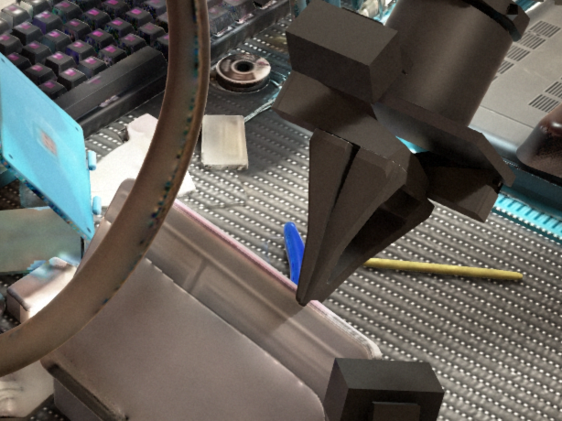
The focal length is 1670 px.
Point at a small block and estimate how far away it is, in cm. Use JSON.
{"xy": [231, 134], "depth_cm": 109.1}
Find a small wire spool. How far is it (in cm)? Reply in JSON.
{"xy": [232, 73], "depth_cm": 114.3}
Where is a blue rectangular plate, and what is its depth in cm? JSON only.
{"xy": [32, 131], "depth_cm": 96.0}
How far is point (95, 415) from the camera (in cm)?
85.6
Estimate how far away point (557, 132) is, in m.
1.005
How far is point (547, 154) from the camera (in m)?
1.014
